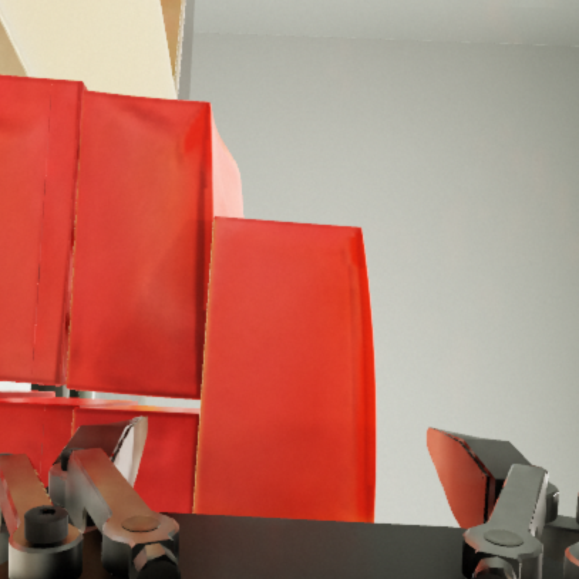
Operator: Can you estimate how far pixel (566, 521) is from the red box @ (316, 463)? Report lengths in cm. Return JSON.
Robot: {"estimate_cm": 7.5}
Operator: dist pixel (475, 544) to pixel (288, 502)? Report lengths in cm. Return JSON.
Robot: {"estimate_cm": 10.3}
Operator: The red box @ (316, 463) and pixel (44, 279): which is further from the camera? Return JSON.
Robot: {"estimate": "pixel (44, 279)"}
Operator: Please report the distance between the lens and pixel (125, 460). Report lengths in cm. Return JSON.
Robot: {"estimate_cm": 18.8}
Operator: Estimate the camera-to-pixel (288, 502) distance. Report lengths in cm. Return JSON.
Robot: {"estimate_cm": 21.6}
